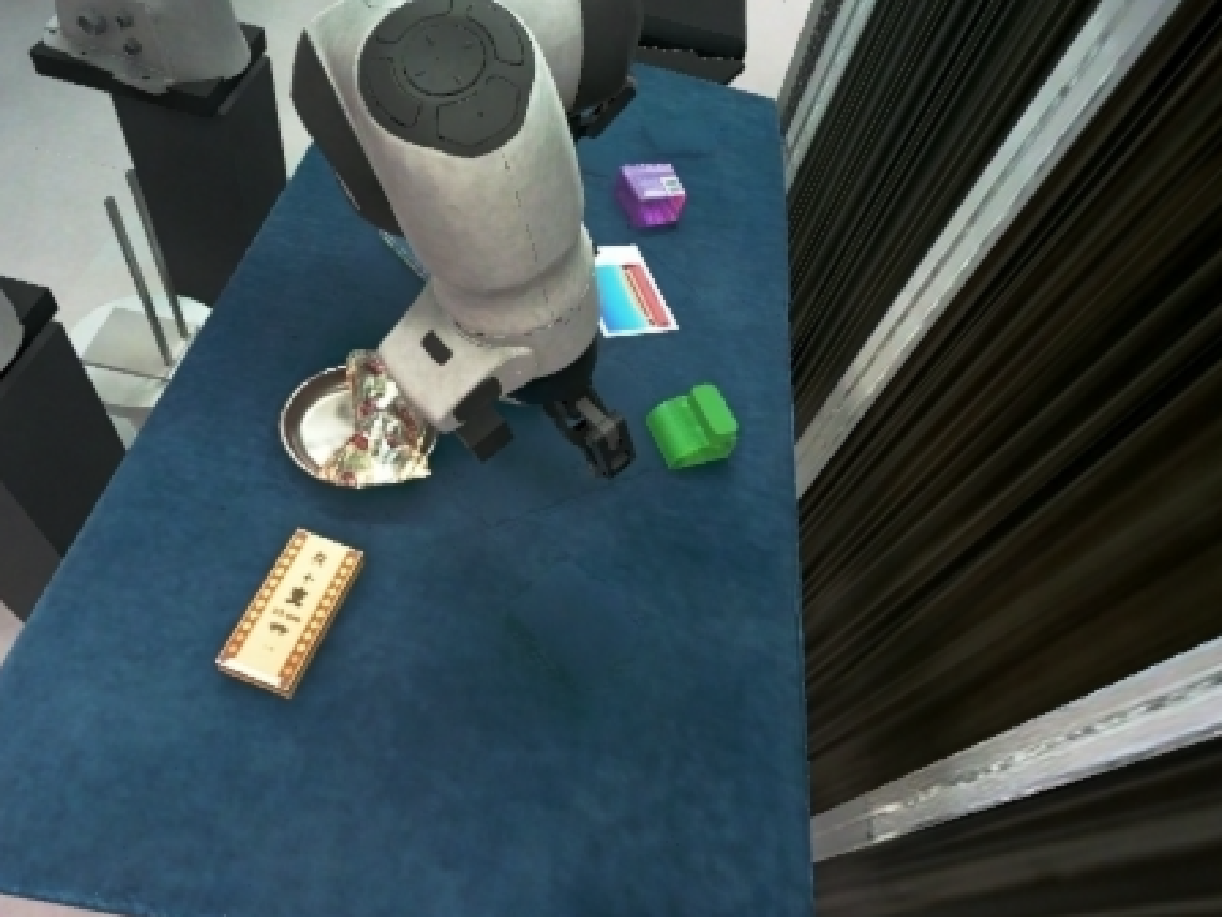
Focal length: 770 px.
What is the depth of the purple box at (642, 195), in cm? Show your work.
True size ≈ 9.0 cm
Edges: (613, 195), (687, 195)
Apparent size = 687 − 613 = 74 px
Distance from the camera = focal length × true size / apparent size = 770 × 9.0 / 74 = 93.6 cm
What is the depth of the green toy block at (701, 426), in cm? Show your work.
True size ≈ 7.5 cm
Edges: (660, 447), (730, 412)
Apparent size = √((730 − 660)² + (447 − 412)²) = 78 px
Distance from the camera = focal length × true size / apparent size = 770 × 7.5 / 78 = 74.0 cm
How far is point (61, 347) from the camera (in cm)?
71.6
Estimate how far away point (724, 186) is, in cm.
100.9
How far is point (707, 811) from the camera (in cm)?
56.7
